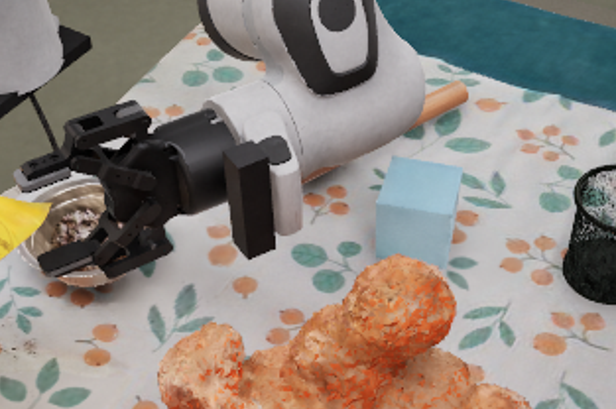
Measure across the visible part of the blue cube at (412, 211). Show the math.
Actual size ≈ 7.2 cm
Opposite edges: (376, 205), (454, 218)
Size in the image = sqrt((454 - 376)^2 + (218 - 205)^2) = 79 px
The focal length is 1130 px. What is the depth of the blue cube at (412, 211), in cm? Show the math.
Distance from the camera = focal length * actual size / size in the image = 1130 * 7.2 / 79 = 103.0 cm
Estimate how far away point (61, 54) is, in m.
1.302
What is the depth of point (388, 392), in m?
0.848
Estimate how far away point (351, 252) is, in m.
1.096
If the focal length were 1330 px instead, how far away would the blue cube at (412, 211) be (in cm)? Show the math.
Distance from the camera = focal length * actual size / size in the image = 1330 * 7.2 / 79 = 121.2 cm
